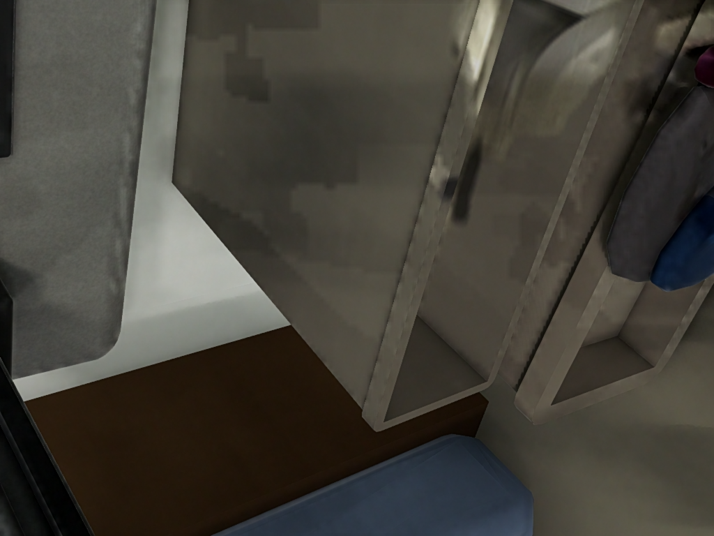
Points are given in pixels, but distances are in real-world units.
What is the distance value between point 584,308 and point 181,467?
600 millimetres

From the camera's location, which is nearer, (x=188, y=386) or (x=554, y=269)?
(x=554, y=269)

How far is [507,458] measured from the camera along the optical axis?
138.1 cm

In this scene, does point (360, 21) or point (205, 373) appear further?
point (205, 373)

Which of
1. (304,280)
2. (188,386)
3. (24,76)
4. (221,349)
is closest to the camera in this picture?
(24,76)

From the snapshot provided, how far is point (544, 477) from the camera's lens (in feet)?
4.34

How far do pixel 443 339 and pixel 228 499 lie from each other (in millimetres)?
383

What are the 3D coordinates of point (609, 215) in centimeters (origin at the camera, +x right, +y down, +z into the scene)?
(23.8, -4.9, 80.5)

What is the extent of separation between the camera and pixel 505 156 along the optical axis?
83.6 centimetres

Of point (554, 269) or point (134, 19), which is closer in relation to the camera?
point (134, 19)

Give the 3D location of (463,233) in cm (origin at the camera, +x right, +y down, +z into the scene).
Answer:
(11.2, -3.6, 90.3)

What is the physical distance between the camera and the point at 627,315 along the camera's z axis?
1.07 meters

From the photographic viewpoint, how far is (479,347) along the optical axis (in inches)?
36.42

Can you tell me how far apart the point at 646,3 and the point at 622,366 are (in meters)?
0.45

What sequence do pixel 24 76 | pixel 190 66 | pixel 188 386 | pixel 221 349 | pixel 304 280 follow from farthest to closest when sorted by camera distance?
pixel 221 349, pixel 188 386, pixel 190 66, pixel 304 280, pixel 24 76

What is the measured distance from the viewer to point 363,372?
0.84 metres

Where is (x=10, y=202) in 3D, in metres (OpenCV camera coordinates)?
(-0.313, -0.059, 0.772)

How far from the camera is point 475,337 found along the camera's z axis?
926mm

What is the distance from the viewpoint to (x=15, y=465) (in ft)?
1.99

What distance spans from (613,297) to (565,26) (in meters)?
0.38

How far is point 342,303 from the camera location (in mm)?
849

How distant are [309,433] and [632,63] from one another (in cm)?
71.2

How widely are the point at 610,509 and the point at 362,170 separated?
720mm
